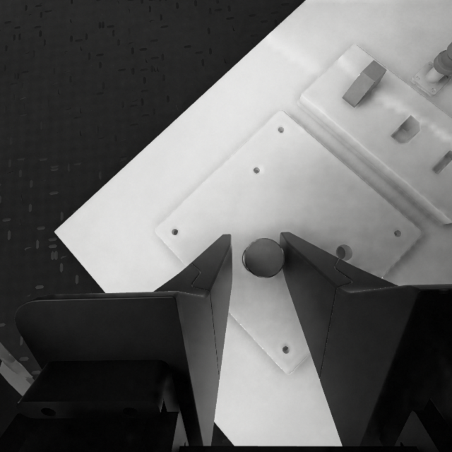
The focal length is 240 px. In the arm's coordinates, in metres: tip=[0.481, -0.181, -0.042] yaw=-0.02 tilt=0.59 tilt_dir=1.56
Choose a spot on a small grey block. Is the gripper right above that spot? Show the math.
Small grey block: pixel (373, 73)
Going straight down, the gripper lands at: (252, 247)
Error right in the image ≈ 0.069 m
Error up in the image ≈ 0.091 m
Image right, in the arm's axes = (cos(yaw), sin(yaw)) = (cos(-0.02), sin(-0.02)) = (1.000, -0.020)
Image up, in the arm's axes = (-sin(yaw), cos(yaw)) = (0.020, 1.000)
Move = error right × image right + error up × image up = 0.069 × (1.000, -0.020) + 0.091 × (0.020, 1.000) = (0.071, 0.090) m
Target = tip + move = (0.481, -0.181) + (0.071, 0.090) = (0.552, -0.091) m
Length of the move = √(0.071² + 0.090²) = 0.115 m
Lined up (within 0.02 m)? 0.115 ≥ 0.02, so no
